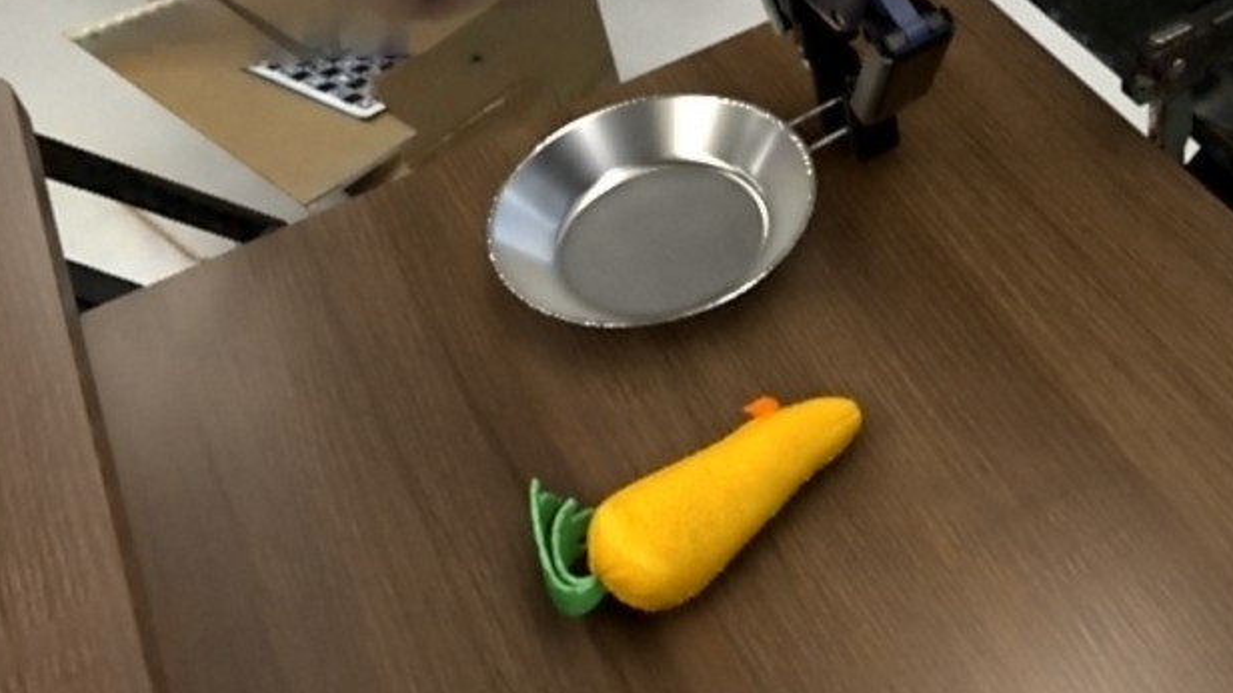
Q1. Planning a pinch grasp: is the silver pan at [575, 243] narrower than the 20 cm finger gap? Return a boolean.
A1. true

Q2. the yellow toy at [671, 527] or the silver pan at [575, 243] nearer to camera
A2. yellow toy

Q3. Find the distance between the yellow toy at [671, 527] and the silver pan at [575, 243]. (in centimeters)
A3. 18.7

